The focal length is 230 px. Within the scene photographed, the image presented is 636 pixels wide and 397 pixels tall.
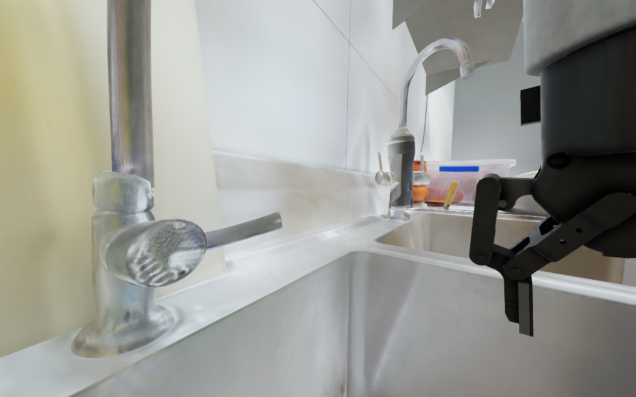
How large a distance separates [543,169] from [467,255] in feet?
2.17

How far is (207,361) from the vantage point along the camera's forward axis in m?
0.13

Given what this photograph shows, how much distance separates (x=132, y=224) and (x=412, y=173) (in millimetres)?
543

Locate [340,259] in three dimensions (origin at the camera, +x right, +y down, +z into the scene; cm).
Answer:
(2.5, 6.9, 25.7)

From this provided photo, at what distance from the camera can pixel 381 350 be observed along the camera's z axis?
277 mm

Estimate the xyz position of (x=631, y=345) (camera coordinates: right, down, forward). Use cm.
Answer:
(23.2, 10.9, 16.8)

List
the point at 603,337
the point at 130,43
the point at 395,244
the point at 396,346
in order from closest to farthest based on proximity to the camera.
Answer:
the point at 130,43, the point at 603,337, the point at 396,346, the point at 395,244

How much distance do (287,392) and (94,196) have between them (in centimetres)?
19.8

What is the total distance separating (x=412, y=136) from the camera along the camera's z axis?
0.54 meters

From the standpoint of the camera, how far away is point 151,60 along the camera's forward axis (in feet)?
0.54

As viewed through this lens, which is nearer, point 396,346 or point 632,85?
point 632,85

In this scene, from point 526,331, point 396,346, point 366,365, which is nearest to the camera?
point 526,331

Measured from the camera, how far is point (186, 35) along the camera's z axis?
7.50 inches

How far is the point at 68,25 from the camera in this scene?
13.0 centimetres

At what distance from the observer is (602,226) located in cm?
11.1

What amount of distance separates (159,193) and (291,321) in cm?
14.2

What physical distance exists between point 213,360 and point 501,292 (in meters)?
0.24

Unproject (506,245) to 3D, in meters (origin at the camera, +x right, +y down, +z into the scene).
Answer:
(0.518, 0.129, 0.625)

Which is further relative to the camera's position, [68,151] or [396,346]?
[396,346]

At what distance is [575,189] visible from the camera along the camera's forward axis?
11.9 cm

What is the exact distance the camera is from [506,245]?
625mm

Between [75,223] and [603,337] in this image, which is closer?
[75,223]

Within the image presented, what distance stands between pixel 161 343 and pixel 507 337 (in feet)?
0.90
